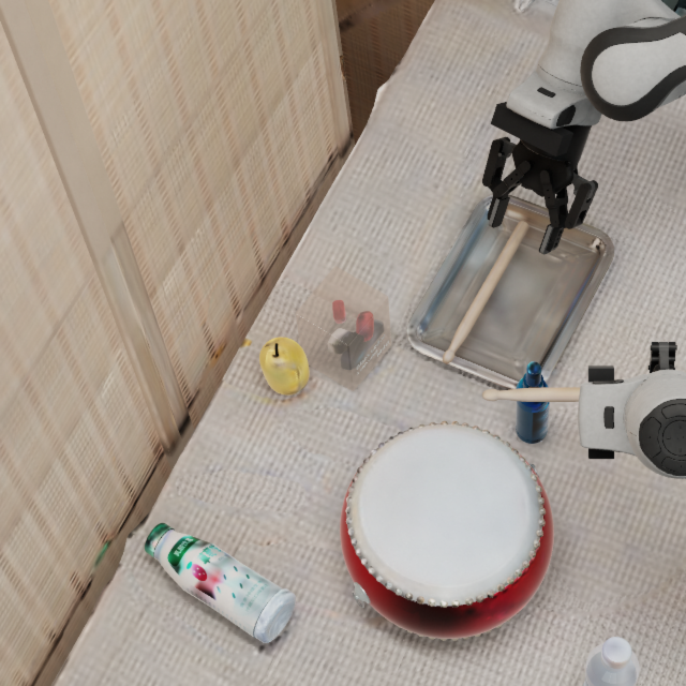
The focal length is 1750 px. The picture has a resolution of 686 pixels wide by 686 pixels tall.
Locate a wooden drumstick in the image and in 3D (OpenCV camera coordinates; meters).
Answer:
[570, 396], at (0.245, 0.057, 1.881)

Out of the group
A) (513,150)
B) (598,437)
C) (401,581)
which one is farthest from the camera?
(513,150)

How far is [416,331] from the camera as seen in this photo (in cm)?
216.5

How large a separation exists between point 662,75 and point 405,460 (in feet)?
1.654

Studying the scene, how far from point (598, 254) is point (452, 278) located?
188 millimetres

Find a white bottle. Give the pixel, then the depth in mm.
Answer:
(187,556), 1987 mm

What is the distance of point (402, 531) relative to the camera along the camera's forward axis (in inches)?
75.15

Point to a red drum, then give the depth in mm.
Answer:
(467, 571), 1882 mm

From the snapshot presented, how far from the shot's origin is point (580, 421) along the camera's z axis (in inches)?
67.08

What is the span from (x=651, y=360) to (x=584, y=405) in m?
0.142

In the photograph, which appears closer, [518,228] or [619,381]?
[619,381]

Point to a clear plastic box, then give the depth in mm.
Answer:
(349, 352), 2062 mm

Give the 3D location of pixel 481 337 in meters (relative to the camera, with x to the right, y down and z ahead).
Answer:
(0.173, -0.007, 2.174)

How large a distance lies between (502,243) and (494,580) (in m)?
0.527

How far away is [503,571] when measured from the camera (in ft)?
6.182

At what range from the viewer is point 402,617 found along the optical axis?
1912mm

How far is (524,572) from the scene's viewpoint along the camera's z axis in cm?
189.8

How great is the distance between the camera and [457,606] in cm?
187.5

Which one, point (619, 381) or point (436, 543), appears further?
point (436, 543)

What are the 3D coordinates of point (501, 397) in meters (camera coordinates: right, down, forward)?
(0.171, 0.059, 1.890)

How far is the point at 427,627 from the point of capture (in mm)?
1910

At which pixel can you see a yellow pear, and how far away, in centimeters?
[282, 366], 208.0 centimeters
